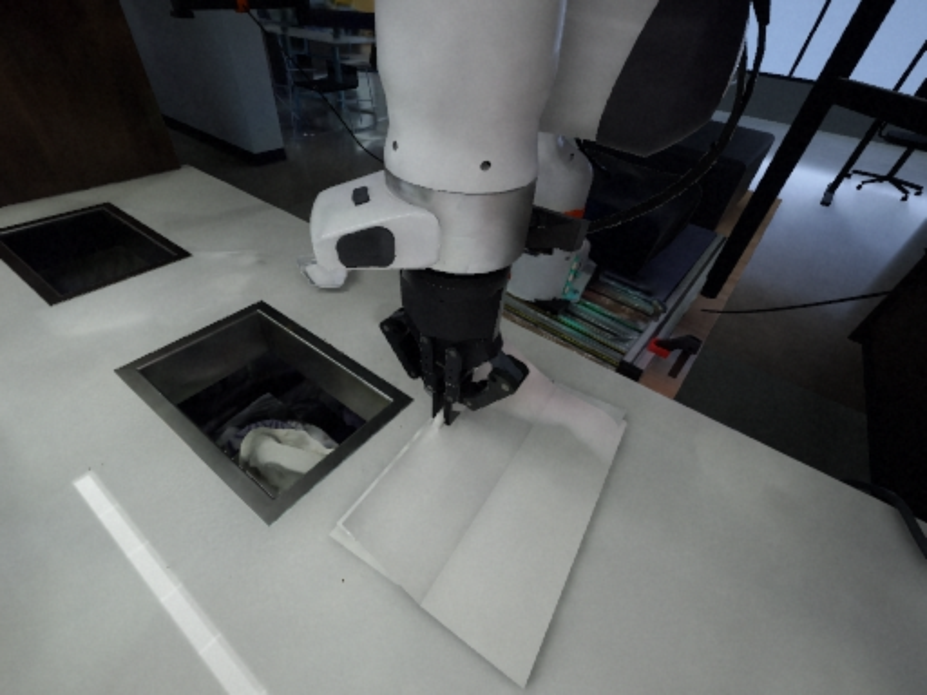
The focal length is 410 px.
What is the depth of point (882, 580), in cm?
36.0
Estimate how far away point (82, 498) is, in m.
0.36
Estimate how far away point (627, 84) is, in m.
0.21
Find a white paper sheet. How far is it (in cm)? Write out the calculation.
Location: (446, 520)
Opposite edges: (421, 432), (575, 556)
Span in pixels = sqrt((575 - 421)**2 + (556 - 432)**2) = 198 px
Physical span ~ 17.0 cm
Distance = focal length * physical span / span in pixels = 410 * 17.0 / 198 = 35.2 cm
